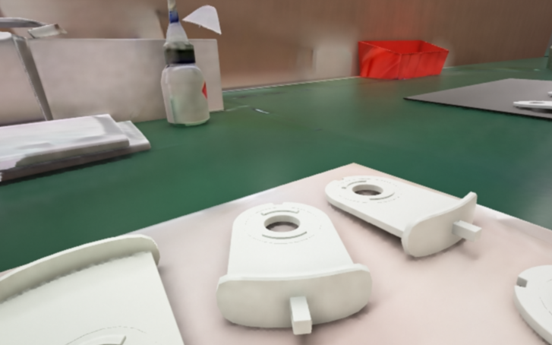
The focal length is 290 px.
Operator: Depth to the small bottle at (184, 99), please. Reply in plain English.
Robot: Maybe 38.4 centimetres.
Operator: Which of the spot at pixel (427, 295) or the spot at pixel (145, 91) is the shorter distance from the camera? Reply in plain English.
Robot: Going with the spot at pixel (427, 295).
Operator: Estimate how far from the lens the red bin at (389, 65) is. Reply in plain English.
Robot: It's about 85.3 centimetres away.
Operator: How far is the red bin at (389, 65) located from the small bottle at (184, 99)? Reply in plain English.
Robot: 69.6 centimetres
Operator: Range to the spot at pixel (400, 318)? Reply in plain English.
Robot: Roughly 10.9 centimetres.
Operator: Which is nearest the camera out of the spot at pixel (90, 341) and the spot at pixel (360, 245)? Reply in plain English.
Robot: The spot at pixel (90, 341), I think.
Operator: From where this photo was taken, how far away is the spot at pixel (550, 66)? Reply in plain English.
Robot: I'd estimate 102.8 centimetres.
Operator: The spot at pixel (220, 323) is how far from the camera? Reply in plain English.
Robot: It's about 10.9 centimetres away.
